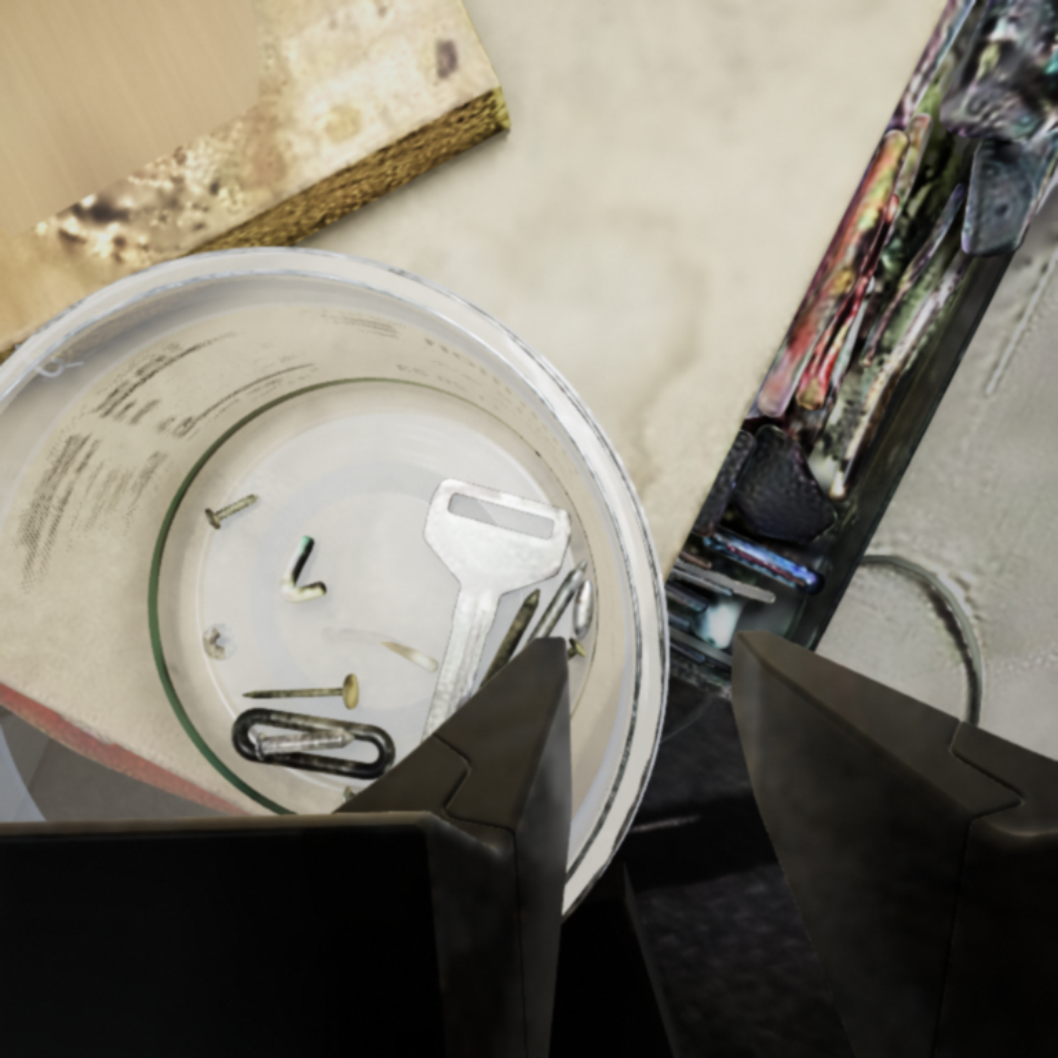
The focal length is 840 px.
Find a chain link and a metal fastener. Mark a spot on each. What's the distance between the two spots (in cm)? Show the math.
Chain link: at (289, 761), depth ≈ 18.5 cm
Metal fastener: at (292, 741), depth ≈ 18.0 cm
Gap across the image ≈ 0.6 cm
Depth gap = 18.5 − 18.0 = 0.5 cm
Distance = √(gap across the image² + depth gap²) = √(0.6² + 0.5²) = 0.8 cm
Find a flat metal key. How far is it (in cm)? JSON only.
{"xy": [517, 565], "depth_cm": 18.1}
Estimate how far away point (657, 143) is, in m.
0.18
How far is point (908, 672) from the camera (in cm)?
106.4
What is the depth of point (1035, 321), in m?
1.04
